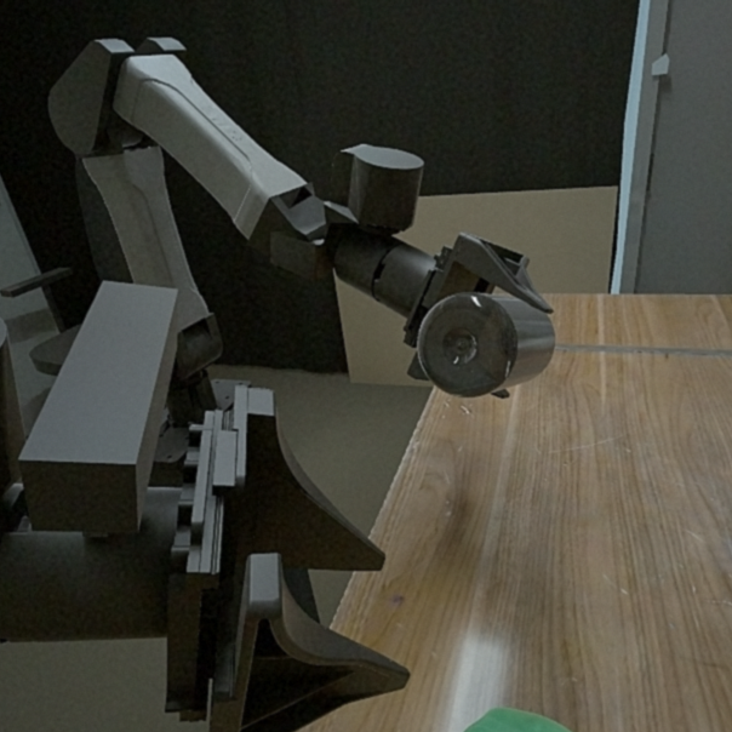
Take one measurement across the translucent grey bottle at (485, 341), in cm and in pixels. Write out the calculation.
Actual size ≈ 6.0 cm
Edge pixels: (485, 293), (485, 396)
Size in the image = 396 − 293 = 103 px
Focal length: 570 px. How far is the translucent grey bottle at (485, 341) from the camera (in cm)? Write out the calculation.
Depth = focal length × actual size / size in the image = 570 × 6.0 / 103 = 33.2 cm
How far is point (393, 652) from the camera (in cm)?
43.2
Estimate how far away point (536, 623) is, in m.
0.440
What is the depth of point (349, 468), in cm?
207.3
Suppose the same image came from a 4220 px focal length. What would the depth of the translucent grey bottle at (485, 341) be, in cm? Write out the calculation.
Depth = focal length × actual size / size in the image = 4220 × 6.0 / 103 = 245.8 cm
